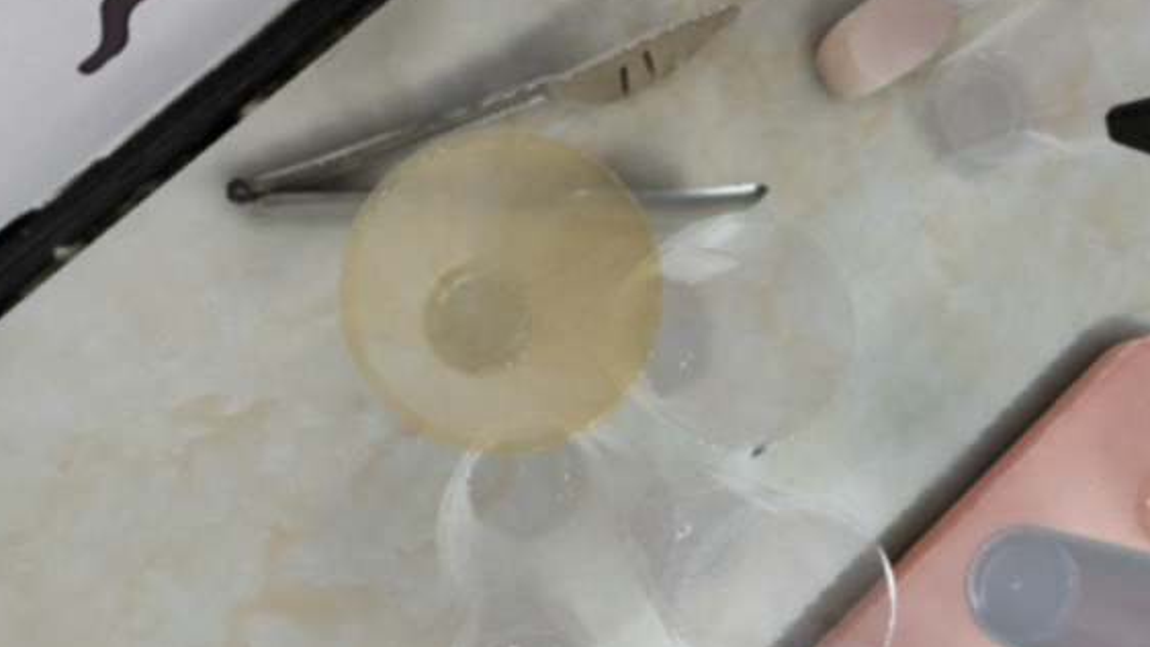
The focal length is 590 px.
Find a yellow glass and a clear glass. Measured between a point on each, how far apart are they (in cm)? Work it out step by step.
Yellow glass: pixel (455, 267), depth ~ 27.5 cm
Clear glass: pixel (770, 594), depth ~ 26.7 cm
Difference across the image ~ 20.7 cm
Depth difference = 27.5 - 26.7 = 0.8 cm
Straight-line distance = sqrt(difference across the image**2 + depth difference**2) = sqrt(20.7**2 + 0.8**2) = 20.7 cm
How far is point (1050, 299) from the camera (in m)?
0.315
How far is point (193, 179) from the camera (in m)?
0.280
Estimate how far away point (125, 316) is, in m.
0.278
